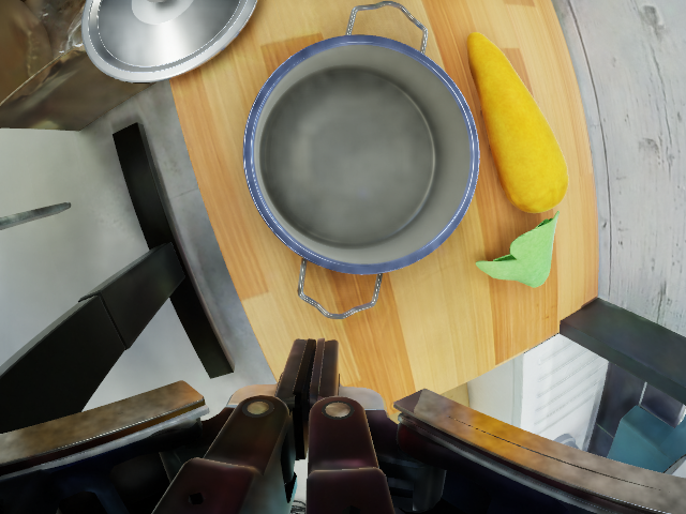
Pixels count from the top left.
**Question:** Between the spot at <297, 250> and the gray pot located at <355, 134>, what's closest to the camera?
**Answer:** the spot at <297, 250>

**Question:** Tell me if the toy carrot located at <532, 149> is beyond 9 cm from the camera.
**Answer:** yes

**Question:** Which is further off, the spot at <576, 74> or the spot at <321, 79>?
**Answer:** the spot at <576, 74>

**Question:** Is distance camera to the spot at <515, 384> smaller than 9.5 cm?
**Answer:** no

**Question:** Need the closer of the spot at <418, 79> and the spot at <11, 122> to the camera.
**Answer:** the spot at <418, 79>

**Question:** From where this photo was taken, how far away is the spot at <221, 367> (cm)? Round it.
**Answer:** 73 cm

